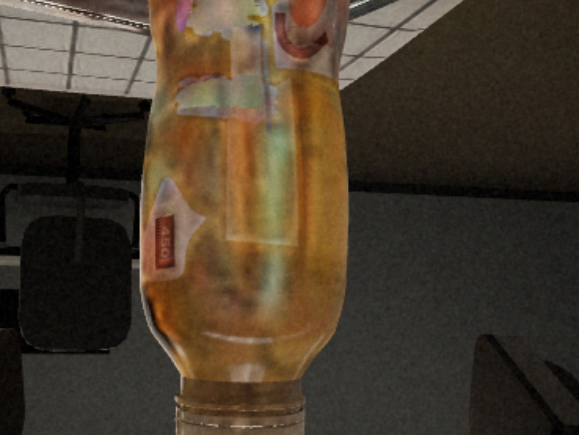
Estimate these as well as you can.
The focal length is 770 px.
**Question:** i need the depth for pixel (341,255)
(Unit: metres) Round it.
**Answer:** 0.23 metres

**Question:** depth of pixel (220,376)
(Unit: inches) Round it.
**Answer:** 9 inches

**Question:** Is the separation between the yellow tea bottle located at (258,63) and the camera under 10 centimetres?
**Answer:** no

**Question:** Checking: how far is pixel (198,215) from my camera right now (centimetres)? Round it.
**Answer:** 21 centimetres

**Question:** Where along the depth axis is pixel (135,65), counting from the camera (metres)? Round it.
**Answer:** 0.46 metres

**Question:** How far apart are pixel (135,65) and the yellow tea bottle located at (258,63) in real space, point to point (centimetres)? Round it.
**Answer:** 26 centimetres

